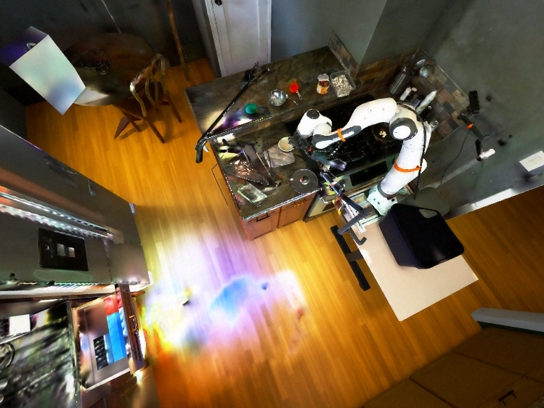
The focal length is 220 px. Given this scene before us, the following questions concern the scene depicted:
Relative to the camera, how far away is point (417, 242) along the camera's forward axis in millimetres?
1267

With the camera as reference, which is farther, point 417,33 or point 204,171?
point 204,171

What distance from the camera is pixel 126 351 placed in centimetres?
123.0

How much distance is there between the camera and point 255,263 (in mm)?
2221

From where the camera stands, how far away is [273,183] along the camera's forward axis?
60.06 inches

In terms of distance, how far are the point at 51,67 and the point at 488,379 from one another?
3.83 meters

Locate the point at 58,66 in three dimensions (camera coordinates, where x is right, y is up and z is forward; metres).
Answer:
(-1.689, 1.083, 1.744)

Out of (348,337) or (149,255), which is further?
(149,255)

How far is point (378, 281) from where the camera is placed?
140.8 cm

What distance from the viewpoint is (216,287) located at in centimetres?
213.4

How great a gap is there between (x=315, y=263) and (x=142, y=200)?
78.01 inches

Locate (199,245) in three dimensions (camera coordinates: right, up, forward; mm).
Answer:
(-749, -435, 2269)

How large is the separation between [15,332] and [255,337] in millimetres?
1541

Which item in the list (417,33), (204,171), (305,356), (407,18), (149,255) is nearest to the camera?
(407,18)

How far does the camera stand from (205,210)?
2.40m

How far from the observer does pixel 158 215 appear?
7.786ft

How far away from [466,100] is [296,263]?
72.09 inches
